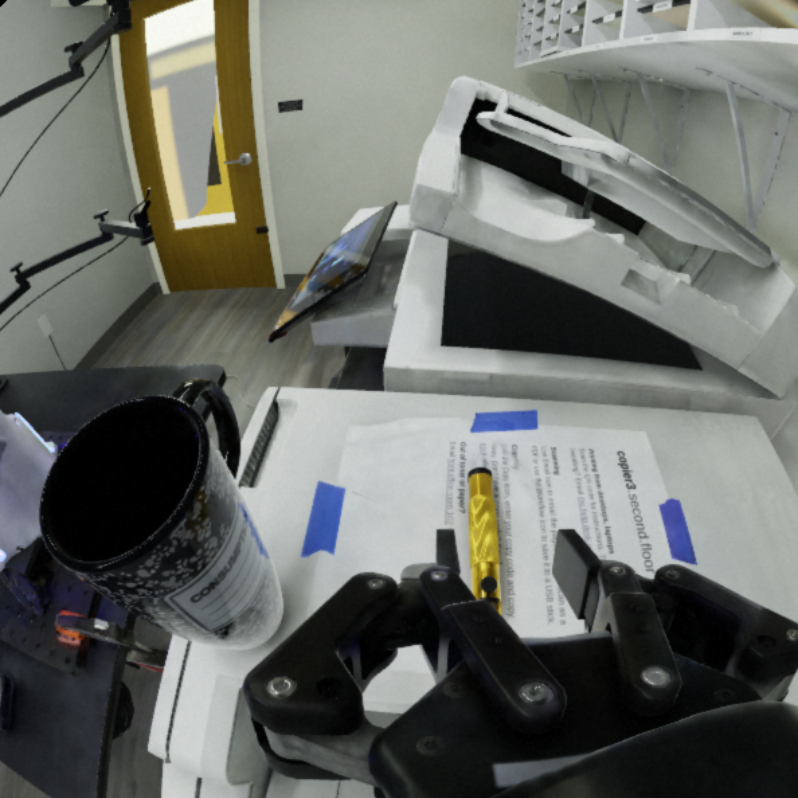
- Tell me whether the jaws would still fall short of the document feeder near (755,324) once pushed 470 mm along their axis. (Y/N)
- N
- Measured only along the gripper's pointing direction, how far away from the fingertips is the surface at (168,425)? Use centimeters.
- 1.2 cm
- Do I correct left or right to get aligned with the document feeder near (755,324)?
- right
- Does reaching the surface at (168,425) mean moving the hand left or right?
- left
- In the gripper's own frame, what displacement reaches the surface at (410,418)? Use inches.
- left: 1.8 in, up: 1.1 in and forward: 8.2 in
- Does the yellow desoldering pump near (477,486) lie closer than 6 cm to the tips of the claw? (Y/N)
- N
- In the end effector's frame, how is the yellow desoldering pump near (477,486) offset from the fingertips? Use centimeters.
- right: 0.5 cm, down: 1.3 cm and forward: 13.3 cm
